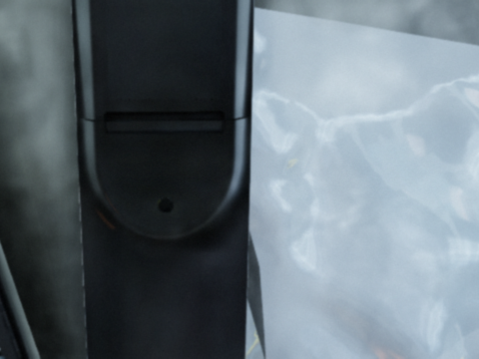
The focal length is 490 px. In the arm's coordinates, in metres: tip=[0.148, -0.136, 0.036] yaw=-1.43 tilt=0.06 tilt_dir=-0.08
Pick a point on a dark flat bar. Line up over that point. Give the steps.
Dark flat bar: at (132, 224)
Where the gripper would land: (205, 192)
Gap right in the image ≈ -0.020 m
Gap up in the image ≈ -0.009 m
Image right, in the arm's axes = (cos(yaw), sin(yaw)) = (cos(-1.43), sin(-1.43)) = (0.140, -0.990)
Image up, in the arm's axes = (-sin(yaw), cos(yaw)) = (0.990, 0.140)
Move = gap right × image right + gap up × image up = -0.020 × (0.140, -0.990) + (-0.009) × (0.990, 0.140) = (-0.012, 0.019) m
New position = tip + move = (0.148, -0.136) + (-0.012, 0.019) = (0.136, -0.117) m
Distance to move = √((-0.012)² + 0.019²) = 0.022 m
Lined up to begin with (within 0.02 m)? 0.022 ≥ 0.02, so no
